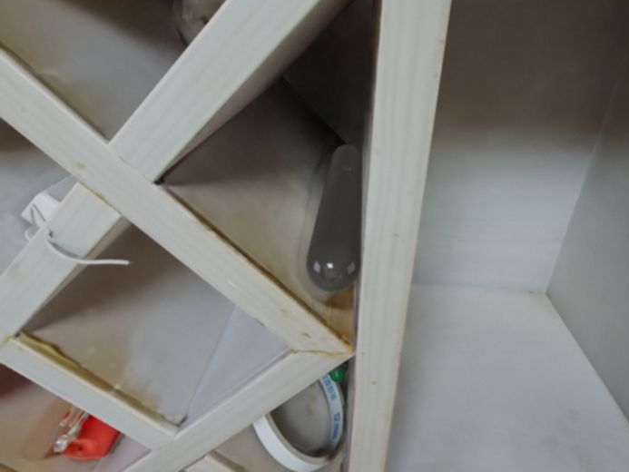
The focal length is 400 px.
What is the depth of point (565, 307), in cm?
44.9
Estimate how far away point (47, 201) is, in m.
0.208
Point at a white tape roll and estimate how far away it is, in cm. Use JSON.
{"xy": [281, 447], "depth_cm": 23.8}
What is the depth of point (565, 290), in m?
0.449
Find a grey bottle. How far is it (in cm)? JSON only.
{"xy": [342, 184], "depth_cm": 23.7}
